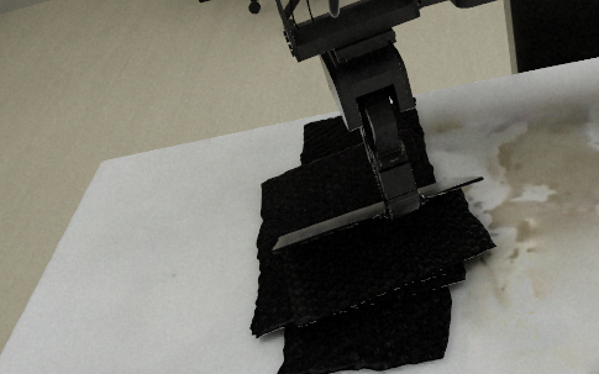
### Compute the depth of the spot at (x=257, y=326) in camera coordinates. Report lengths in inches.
26.1 in

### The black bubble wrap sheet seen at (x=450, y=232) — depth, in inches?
26.4 in

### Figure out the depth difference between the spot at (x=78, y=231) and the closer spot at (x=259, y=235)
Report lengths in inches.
5.4 in

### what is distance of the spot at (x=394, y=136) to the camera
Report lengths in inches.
20.4 in

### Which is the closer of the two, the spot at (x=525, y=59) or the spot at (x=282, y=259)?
the spot at (x=282, y=259)

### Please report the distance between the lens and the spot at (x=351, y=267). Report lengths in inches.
26.5 in

